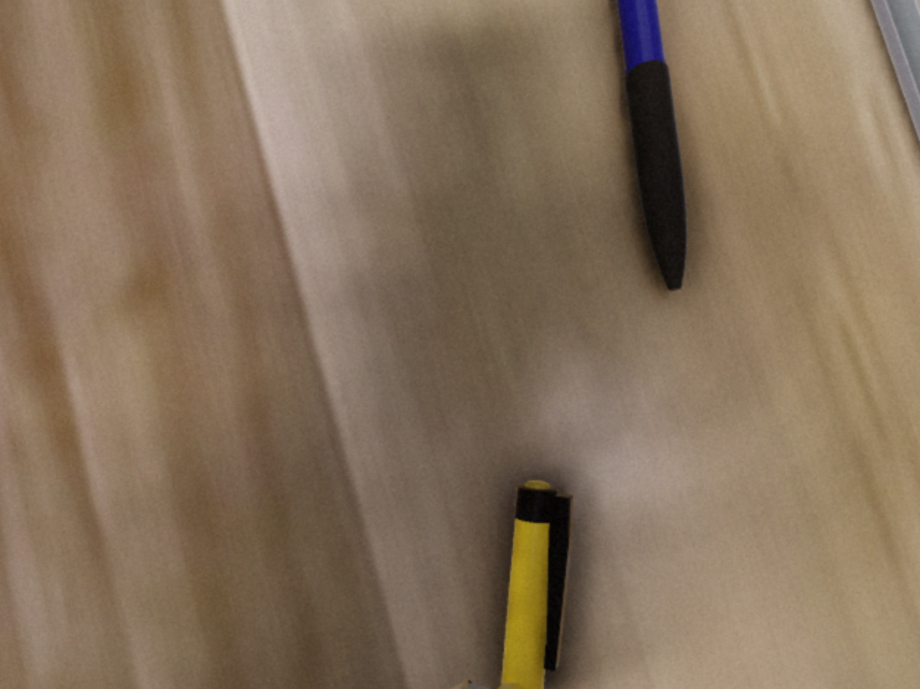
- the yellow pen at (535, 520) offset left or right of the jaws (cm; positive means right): +1
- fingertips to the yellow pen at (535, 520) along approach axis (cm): 3
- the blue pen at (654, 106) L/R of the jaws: right
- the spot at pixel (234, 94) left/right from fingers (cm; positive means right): -7
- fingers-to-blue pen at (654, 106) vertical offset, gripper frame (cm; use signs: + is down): -10
